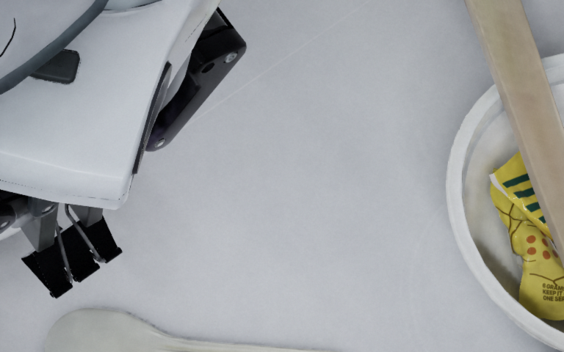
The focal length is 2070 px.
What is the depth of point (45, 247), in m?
0.77
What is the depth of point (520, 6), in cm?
94.0
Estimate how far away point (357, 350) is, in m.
0.92
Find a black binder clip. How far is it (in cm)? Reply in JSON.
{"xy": [59, 281], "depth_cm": 78.4}
